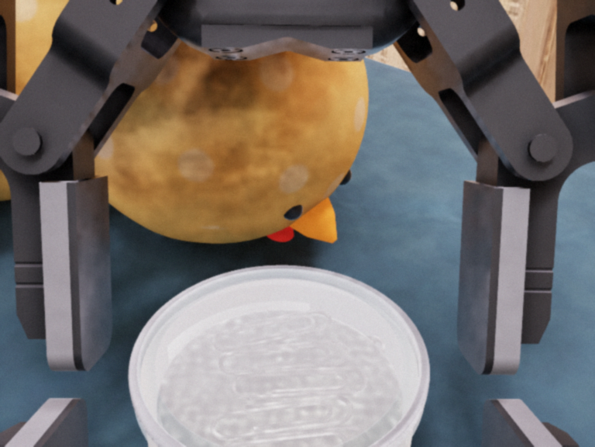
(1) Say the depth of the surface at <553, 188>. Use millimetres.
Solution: 127 millimetres
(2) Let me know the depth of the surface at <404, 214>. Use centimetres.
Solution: 25.0 centimetres
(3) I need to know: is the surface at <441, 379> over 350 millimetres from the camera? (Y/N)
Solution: N
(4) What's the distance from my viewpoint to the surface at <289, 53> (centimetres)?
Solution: 17.4 centimetres
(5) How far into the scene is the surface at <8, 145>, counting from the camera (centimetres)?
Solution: 11.9 centimetres
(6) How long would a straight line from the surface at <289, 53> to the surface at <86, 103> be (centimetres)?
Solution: 7.0 centimetres
